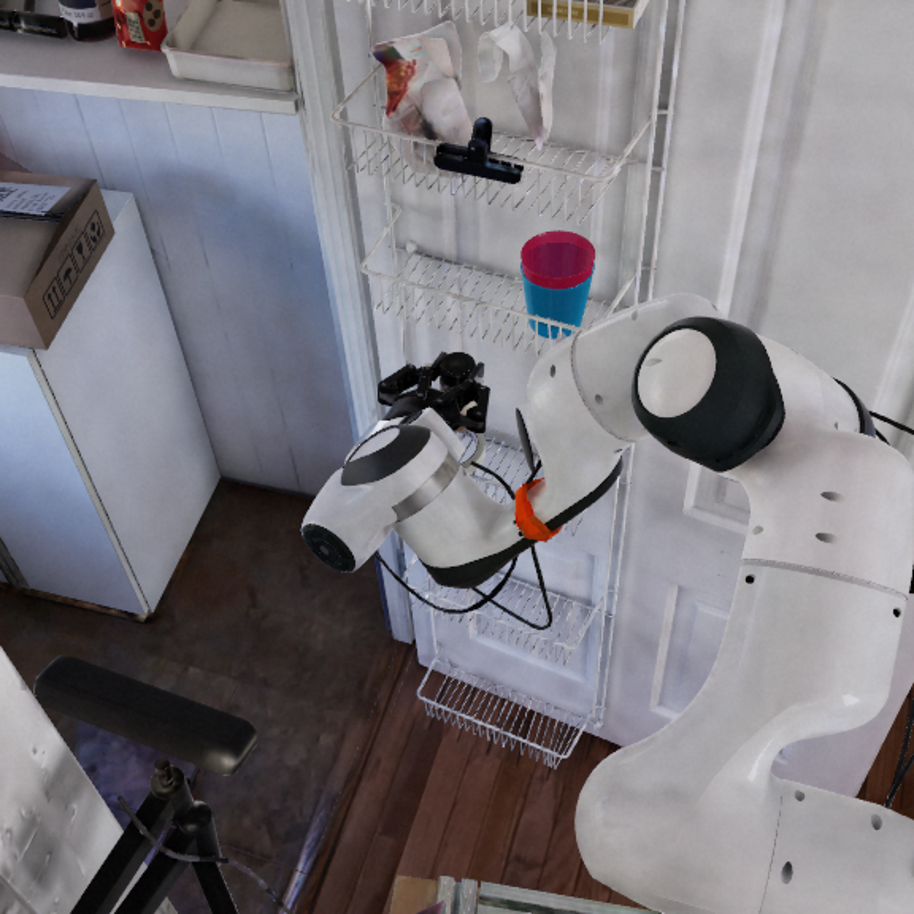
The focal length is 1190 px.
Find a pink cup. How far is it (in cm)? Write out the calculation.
Pixel: (570, 265)
Opposite edges: (522, 259), (594, 259)
Apparent span = 594 - 522 = 72 px
True span ~ 7.6 cm
Distance = focal length * true span / apparent span = 1190 * 7.6 / 72 = 125.6 cm
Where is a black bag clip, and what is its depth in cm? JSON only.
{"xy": [454, 162], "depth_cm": 112.2}
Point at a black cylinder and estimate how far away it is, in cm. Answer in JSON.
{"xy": [51, 26], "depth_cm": 156.1}
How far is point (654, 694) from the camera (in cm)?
193.0
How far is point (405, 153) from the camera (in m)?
1.204
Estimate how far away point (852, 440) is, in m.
0.816
